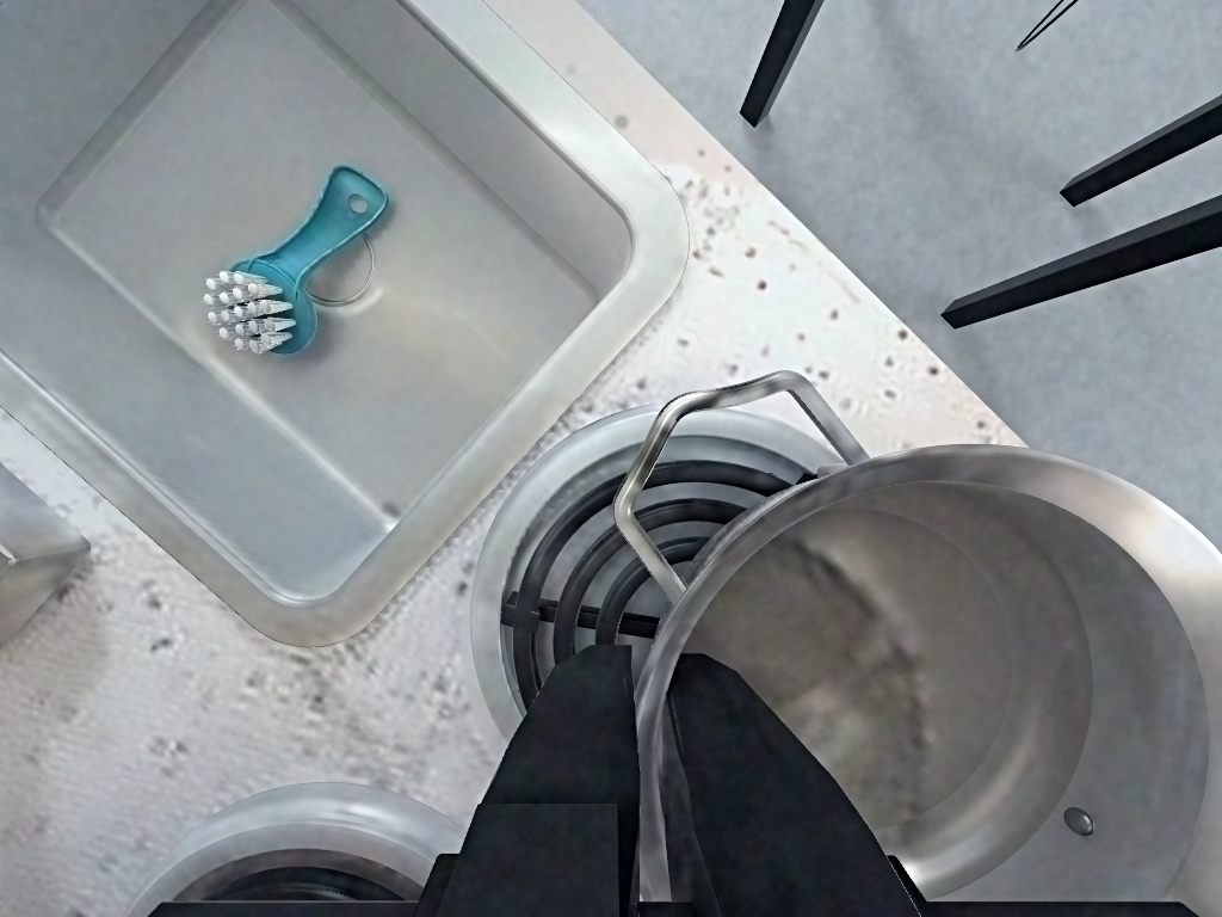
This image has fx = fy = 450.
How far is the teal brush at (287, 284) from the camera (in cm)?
18.8
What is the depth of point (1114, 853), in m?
0.079
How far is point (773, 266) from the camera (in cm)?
13.8
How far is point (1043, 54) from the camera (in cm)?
72.0
